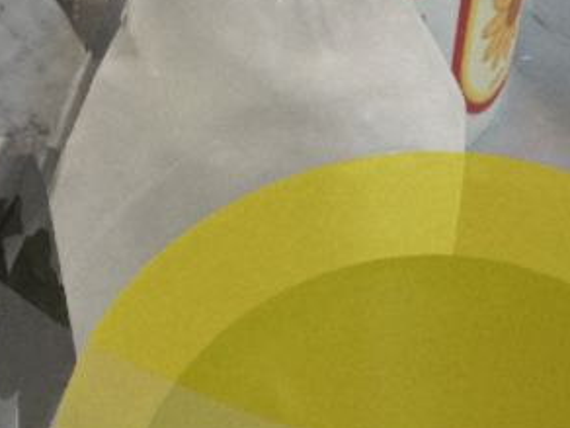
How far away does the spot at pixel (57, 294) sit from the point where this was shot? Answer in a sentence.
Answer: It's 88 millimeters away.
please estimate depth for the spot at pixel (61, 309)
Tell me briefly.
Answer: Maybe 90 millimeters.
I'd like the distance from the camera to the spot at pixel (40, 284). Answer in a sentence.
Answer: The spot at pixel (40, 284) sits about 83 millimeters away.
